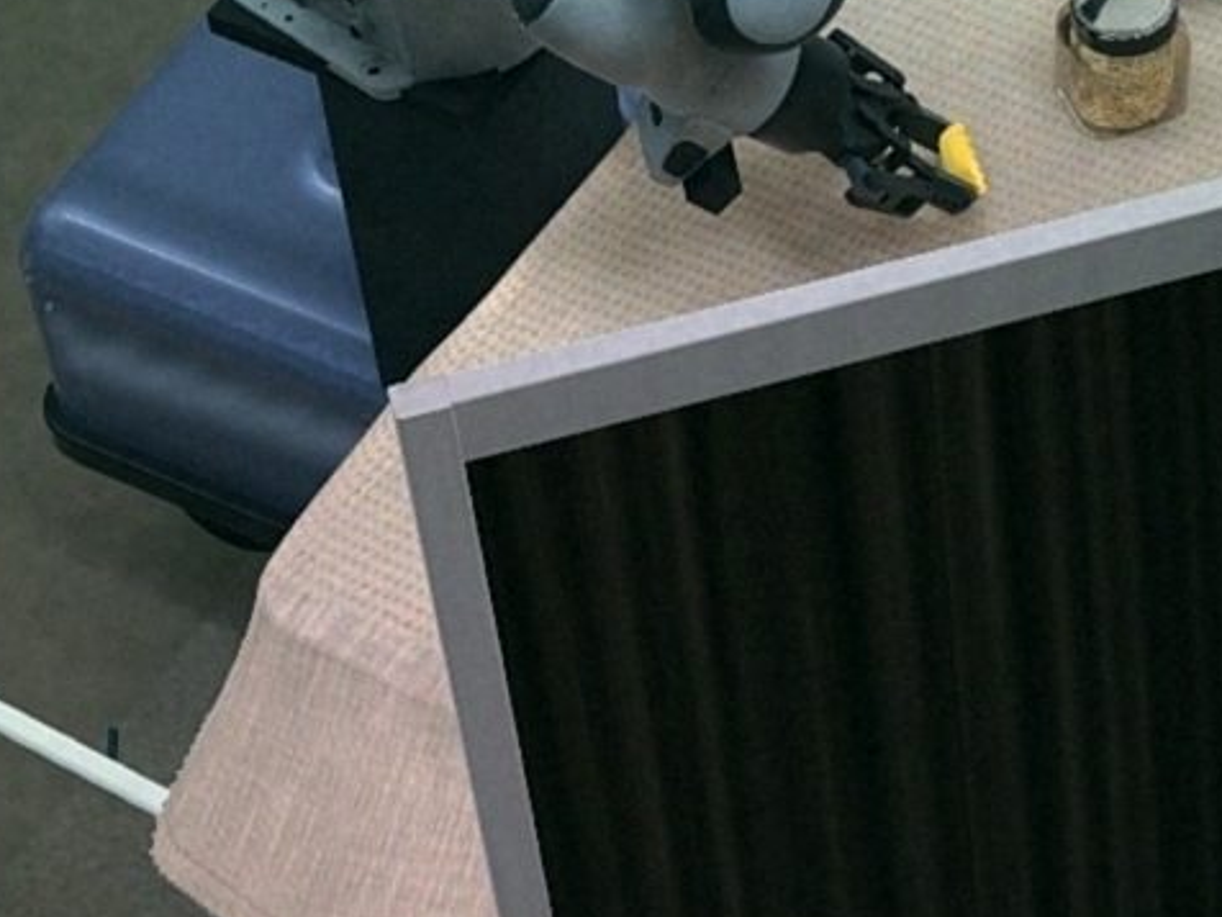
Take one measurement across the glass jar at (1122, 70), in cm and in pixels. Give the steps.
Physical size ≈ 9.1 cm
Endpoints: (1052, 70), (1190, 70)
Size in pixels = 1190 − 1052 = 138 px
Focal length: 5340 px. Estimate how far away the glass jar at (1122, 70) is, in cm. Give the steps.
Depth = focal length × physical size / size in pixels = 5340 × 9.1 / 138 = 352.1 cm
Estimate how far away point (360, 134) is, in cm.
357.3
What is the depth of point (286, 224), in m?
3.924
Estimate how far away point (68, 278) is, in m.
3.943
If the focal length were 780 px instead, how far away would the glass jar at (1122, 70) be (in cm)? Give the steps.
Depth = focal length × physical size / size in pixels = 780 × 9.1 / 138 = 51.4 cm
